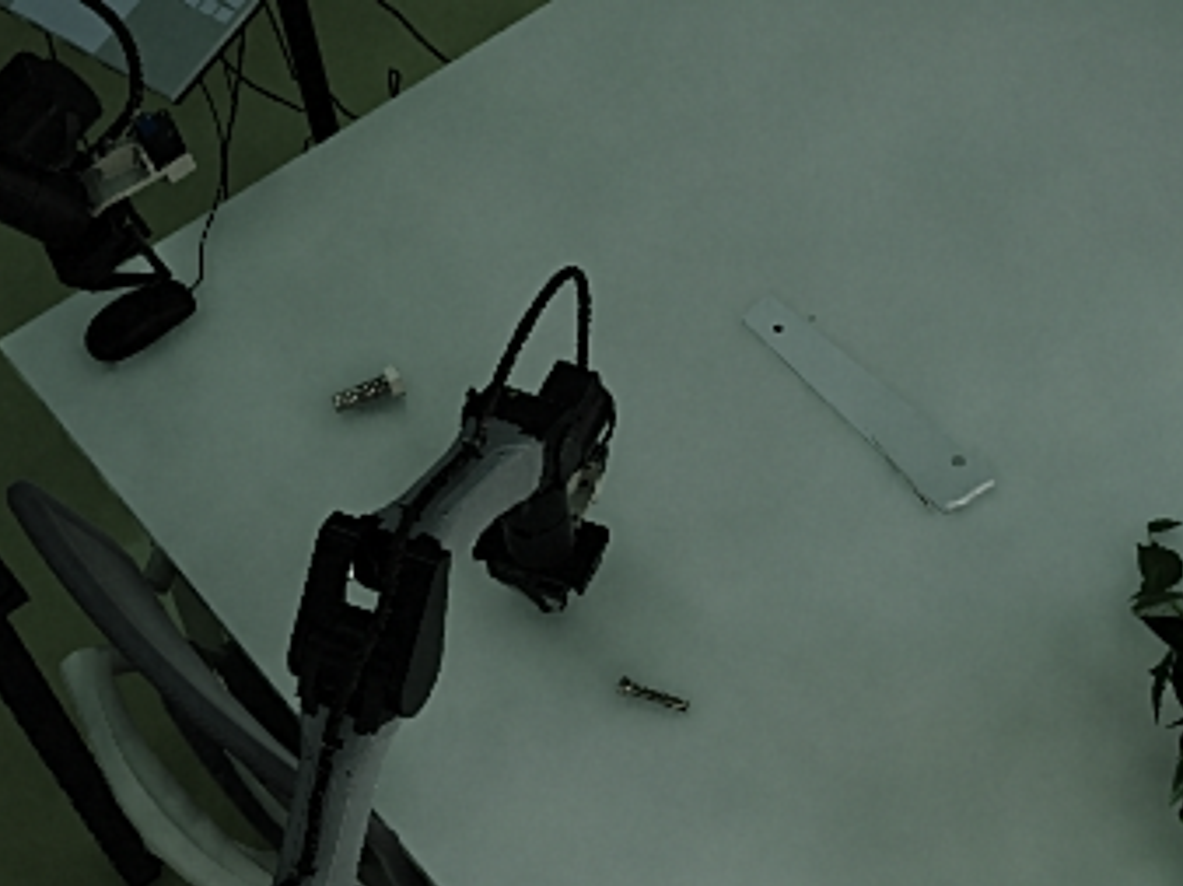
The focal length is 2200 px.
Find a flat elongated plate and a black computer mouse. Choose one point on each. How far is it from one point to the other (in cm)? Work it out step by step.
Flat elongated plate: at (932, 478), depth ≈ 197.9 cm
Black computer mouse: at (113, 337), depth ≈ 207.1 cm
Difference in the image plane ≈ 77.2 cm
Depth difference = 207.1 - 197.9 = 9.2 cm
Straight-line distance = √(difference in the image plane² + depth difference²) = √(77.2² + 9.2²) = 77.7 cm
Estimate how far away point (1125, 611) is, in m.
1.91
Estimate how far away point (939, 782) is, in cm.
184.0
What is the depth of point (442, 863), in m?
1.83
